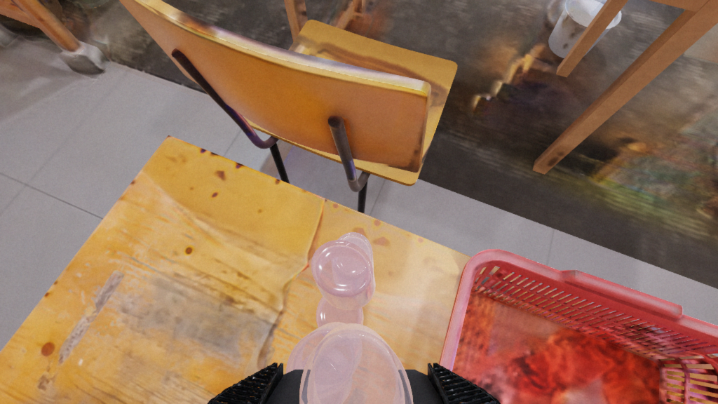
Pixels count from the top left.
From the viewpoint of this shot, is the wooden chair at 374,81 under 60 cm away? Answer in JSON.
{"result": true}

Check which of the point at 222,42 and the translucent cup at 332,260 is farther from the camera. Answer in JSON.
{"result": "point at 222,42"}

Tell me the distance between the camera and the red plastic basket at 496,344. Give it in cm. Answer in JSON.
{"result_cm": 40.4}

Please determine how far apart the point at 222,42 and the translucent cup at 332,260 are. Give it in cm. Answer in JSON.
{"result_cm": 24.7}

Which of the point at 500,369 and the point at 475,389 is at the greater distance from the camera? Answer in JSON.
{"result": "point at 500,369"}

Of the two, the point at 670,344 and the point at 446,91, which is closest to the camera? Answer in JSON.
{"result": "point at 670,344"}

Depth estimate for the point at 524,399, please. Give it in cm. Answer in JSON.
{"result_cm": 38.1}

